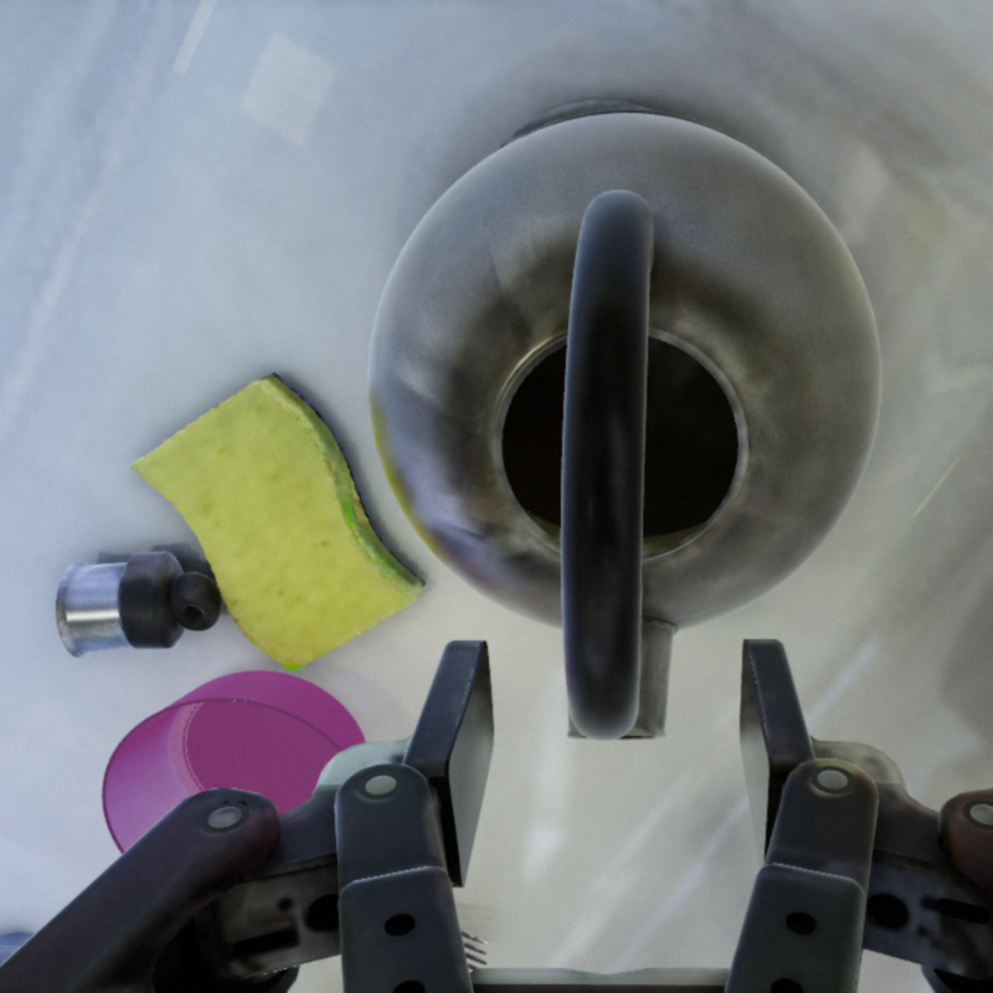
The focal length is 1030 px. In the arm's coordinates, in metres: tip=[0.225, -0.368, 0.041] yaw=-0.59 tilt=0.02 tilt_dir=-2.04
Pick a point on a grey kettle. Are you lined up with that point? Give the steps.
Grey kettle: pixel (693, 336)
Where the gripper would land: (617, 587)
Offset right in the image: about 0.022 m
Offset up in the image: about 0.029 m
Image right, in the arm's axes = (cos(yaw), sin(yaw)) = (cos(-0.59), sin(-0.59)) = (0.831, -0.556)
Image up, in the arm's axes = (-sin(yaw), cos(yaw)) = (0.556, 0.831)
Move = offset right * image right + offset up * image up = 0.022 * (0.831, -0.556) + 0.029 * (0.556, 0.831) = (0.034, 0.012) m
Goal = tip + move = (0.225, -0.368) + (0.034, 0.012) = (0.259, -0.356) m
Distance to move = sqrt(0.034^2 + 0.012^2) = 0.036 m
Lined up (within 0.02 m)? 0.036 >= 0.02, so no
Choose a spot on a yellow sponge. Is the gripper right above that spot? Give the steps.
Yellow sponge: pixel (248, 489)
Where the gripper would land: (617, 587)
Offset right in the image: about -0.158 m
Offset up in the image: about -0.062 m, ignoring height (the point only appears above the landing spot because of the viewpoint)
Image right, in the arm's axes = (cos(yaw), sin(yaw)) = (cos(-0.59), sin(-0.59)) = (0.831, -0.556)
Image up, in the arm's axes = (-sin(yaw), cos(yaw)) = (0.556, 0.831)
Move = offset right * image right + offset up * image up = -0.158 * (0.831, -0.556) + (-0.062) * (0.556, 0.831) = (-0.166, 0.036) m
Goal = tip + move = (0.225, -0.368) + (-0.166, 0.036) = (0.059, -0.332) m
Distance to move = sqrt((-0.166)^2 + 0.036^2) = 0.170 m
Lined up (within 0.02 m)? 0.170 >= 0.02, so no
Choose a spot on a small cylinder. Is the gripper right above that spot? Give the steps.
Small cylinder: pixel (150, 618)
Where the gripper would land: (617, 587)
Offset right in the image: about -0.202 m
Offset up in the image: about -0.115 m
Image right, in the arm's axes = (cos(yaw), sin(yaw)) = (cos(-0.59), sin(-0.59)) = (0.831, -0.556)
Image up, in the arm's axes = (-sin(yaw), cos(yaw)) = (0.556, 0.831)
Move = offset right * image right + offset up * image up = -0.202 * (0.831, -0.556) + (-0.115) * (0.556, 0.831) = (-0.232, 0.017) m
Goal = tip + move = (0.225, -0.368) + (-0.232, 0.017) = (-0.007, -0.351) m
Distance to move = sqrt((-0.232)^2 + 0.017^2) = 0.233 m
Lined up (within 0.02 m)? 0.233 >= 0.02, so no
